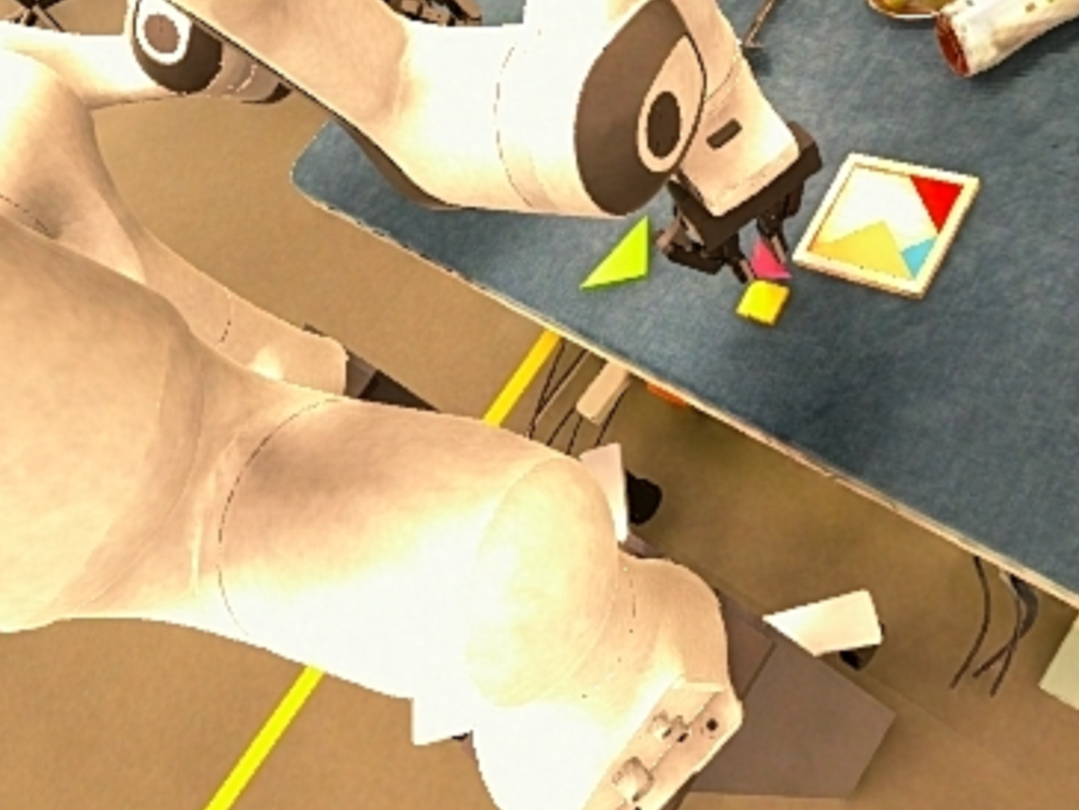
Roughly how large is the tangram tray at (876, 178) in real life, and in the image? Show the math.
Real span ≈ 11.8 cm
Edges: (821, 202), (951, 239)
Apparent span = sqrt((951 - 821)^2 + (239 - 202)^2) = 135 px
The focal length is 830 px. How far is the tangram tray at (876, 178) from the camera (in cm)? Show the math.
Depth = focal length * real span / apparent span = 830 * 11.8 / 135 = 72.5 cm
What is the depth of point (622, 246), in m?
0.804
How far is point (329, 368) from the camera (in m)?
0.857
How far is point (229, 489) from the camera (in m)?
0.310
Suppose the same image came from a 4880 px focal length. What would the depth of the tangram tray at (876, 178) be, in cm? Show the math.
Depth = focal length * real span / apparent span = 4880 * 11.8 / 135 = 426.5 cm
